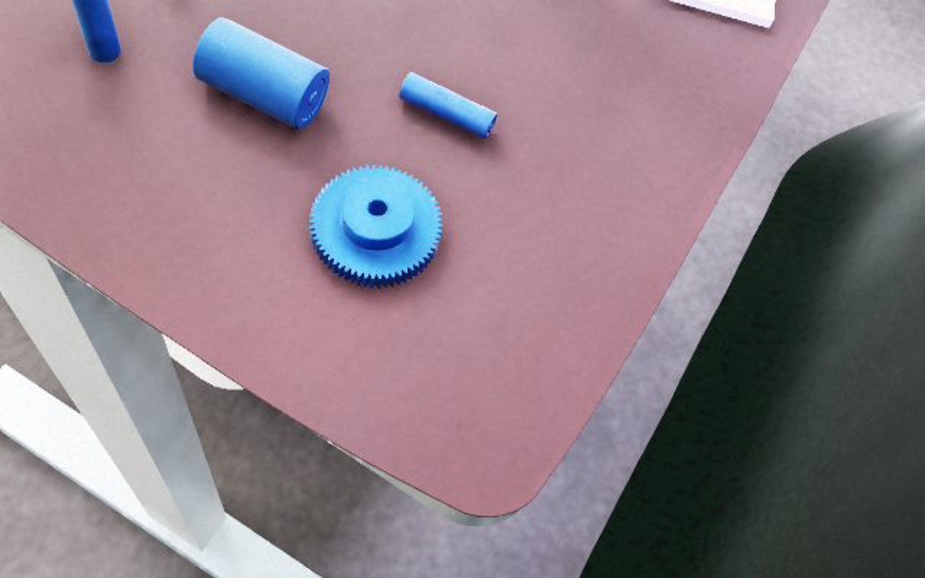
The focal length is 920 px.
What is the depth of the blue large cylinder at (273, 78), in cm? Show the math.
Real size ≈ 6.5 cm
Edges: (198, 42), (322, 103)
Apparent size = √((322 - 198)² + (103 - 42)²) = 138 px
Distance = focal length · real size / apparent size = 920 · 6.5 / 138 = 43.3 cm
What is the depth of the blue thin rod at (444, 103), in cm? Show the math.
Real size ≈ 5.0 cm
Edges: (403, 83), (492, 127)
Apparent size = √((492 - 403)² + (127 - 83)²) = 99 px
Distance = focal length · real size / apparent size = 920 · 5.0 / 99 = 46.5 cm
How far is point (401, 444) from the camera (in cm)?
39.7
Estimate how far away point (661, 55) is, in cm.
52.1
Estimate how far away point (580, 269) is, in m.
0.450
